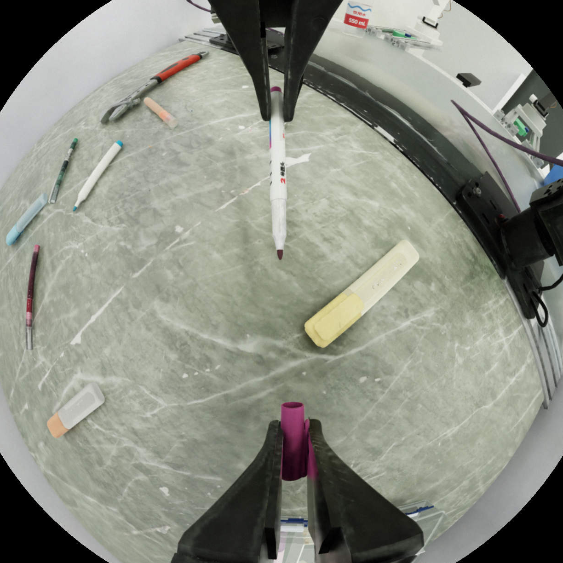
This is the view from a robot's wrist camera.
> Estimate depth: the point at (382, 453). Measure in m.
0.148 m
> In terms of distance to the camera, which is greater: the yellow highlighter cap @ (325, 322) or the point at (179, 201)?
the point at (179, 201)
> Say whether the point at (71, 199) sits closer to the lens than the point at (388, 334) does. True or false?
false
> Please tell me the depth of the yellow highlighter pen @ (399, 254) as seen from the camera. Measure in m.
0.172 m
